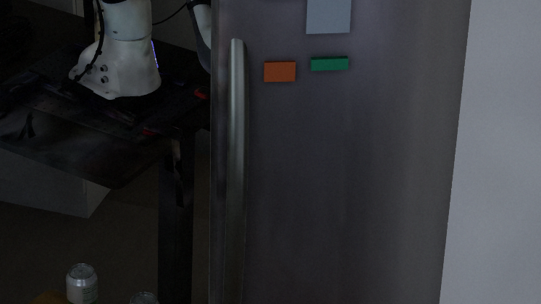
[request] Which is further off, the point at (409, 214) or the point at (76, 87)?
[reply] point at (76, 87)
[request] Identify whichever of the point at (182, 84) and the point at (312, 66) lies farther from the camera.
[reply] point at (182, 84)
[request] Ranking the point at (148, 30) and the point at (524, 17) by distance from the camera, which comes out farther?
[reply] point at (148, 30)
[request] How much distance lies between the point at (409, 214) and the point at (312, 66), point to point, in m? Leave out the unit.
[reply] 0.36
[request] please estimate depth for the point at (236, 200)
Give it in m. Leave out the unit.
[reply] 2.30
